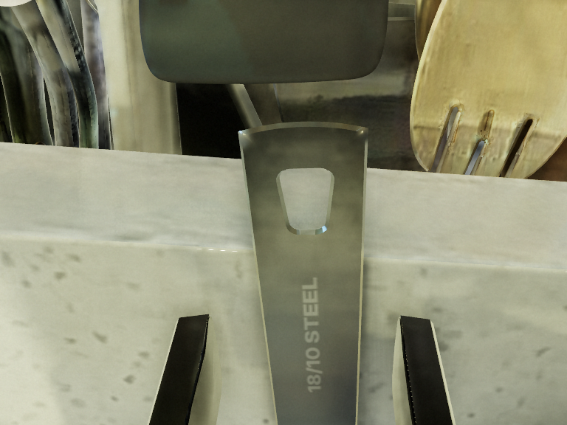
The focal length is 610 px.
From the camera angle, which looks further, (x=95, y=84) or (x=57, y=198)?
(x=95, y=84)

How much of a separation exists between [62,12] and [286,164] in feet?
0.422

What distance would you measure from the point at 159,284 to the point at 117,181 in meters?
0.028

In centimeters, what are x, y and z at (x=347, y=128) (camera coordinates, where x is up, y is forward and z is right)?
(1.5, 10.7, 1.1)

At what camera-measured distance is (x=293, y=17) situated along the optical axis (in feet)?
0.634

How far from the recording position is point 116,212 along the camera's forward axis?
134mm

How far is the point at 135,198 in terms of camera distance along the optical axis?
139 mm

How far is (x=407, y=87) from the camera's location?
0.256m

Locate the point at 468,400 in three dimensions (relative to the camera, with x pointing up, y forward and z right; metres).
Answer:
(-0.047, 0.151, 0.046)

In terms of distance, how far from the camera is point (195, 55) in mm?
195

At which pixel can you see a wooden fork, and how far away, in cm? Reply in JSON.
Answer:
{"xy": [557, 68], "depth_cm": 19.5}

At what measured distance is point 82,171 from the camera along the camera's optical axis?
0.147 metres

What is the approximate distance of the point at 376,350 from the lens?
142 mm

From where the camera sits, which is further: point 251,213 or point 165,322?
point 165,322

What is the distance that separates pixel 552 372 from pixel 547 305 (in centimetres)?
2.3

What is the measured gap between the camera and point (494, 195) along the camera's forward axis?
14.8cm

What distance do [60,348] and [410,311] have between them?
81mm
